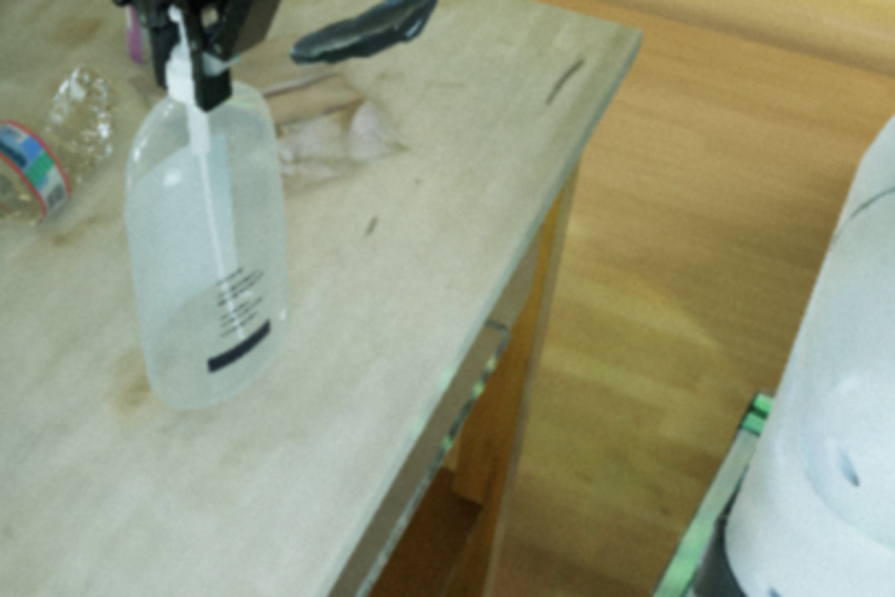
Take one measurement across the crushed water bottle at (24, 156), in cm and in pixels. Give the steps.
Actual span: about 7.6 cm
Endpoints: (0, 121), (58, 205)
Span in pixels = sqrt((58 - 0)^2 + (205 - 121)^2) = 102 px
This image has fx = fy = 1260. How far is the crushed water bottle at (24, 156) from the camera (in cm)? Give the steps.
Depth = focal length * actual span / span in pixels = 1260 * 7.6 / 102 = 93.9 cm
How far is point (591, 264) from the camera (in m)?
2.237
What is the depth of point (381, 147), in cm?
102.0
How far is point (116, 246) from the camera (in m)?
0.924
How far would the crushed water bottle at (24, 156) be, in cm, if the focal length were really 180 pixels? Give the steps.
Depth = focal length * actual span / span in pixels = 180 * 7.6 / 102 = 13.4 cm
